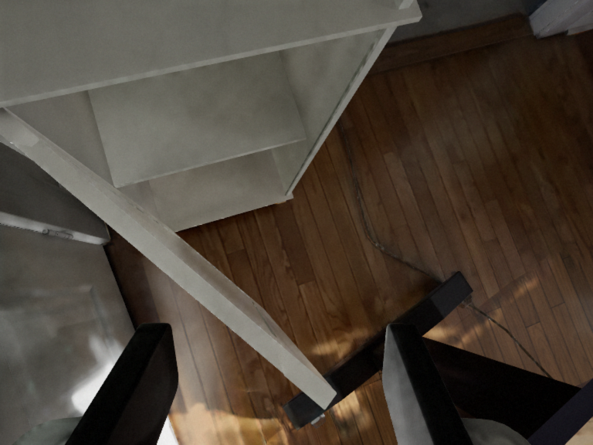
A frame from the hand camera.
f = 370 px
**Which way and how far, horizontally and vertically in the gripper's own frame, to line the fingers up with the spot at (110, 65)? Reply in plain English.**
It's 13.3 centimeters to the left and 6.9 centimeters up.

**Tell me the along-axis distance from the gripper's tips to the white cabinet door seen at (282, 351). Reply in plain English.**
It's 13.4 centimeters.

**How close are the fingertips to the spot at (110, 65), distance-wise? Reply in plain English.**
Close to 26.3 centimeters.

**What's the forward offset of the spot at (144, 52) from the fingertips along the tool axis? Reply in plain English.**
The spot at (144, 52) is 22.5 centimeters ahead.

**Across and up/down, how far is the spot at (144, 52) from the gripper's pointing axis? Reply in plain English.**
Aligning the claw with the spot at (144, 52) in the gripper frame takes 11.1 centimeters to the left and 7.8 centimeters up.

